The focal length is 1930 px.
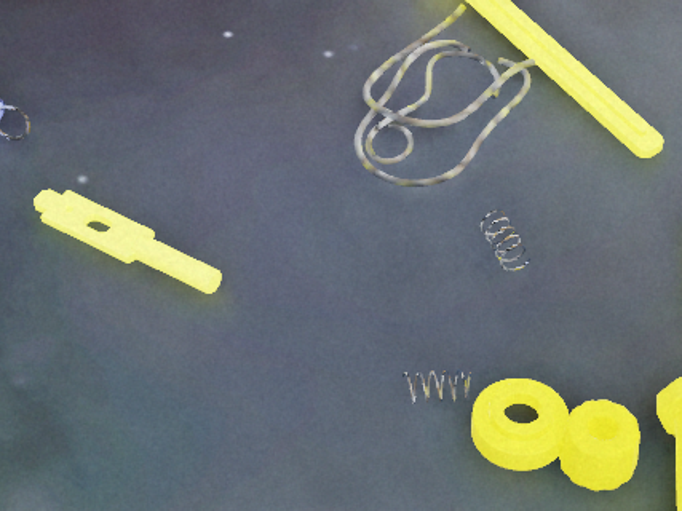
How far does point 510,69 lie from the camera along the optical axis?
52.9 centimetres

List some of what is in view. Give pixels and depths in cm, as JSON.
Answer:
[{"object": "yellow ring", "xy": [492, 433], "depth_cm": 44.5}, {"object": "yellow slotted bar", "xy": [134, 237], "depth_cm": 48.9}, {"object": "yellow nut", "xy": [593, 444], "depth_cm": 43.5}]

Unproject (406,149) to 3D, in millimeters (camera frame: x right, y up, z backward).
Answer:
(17, 28, -513)

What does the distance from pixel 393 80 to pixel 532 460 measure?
0.131 metres

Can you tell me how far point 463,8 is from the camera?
0.550 meters

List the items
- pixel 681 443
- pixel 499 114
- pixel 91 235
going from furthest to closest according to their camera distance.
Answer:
pixel 499 114 → pixel 91 235 → pixel 681 443

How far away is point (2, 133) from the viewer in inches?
20.29

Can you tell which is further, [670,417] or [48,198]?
[48,198]

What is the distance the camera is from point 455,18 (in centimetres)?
54.8

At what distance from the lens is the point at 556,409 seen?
0.450 meters

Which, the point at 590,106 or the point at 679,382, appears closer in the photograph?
the point at 679,382

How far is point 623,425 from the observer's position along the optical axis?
1.440 feet

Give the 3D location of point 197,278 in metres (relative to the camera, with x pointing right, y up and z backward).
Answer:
(-0.036, -0.006, -0.478)

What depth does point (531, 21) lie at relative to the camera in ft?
1.774

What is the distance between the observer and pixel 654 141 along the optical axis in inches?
20.21

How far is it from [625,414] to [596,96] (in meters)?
0.114
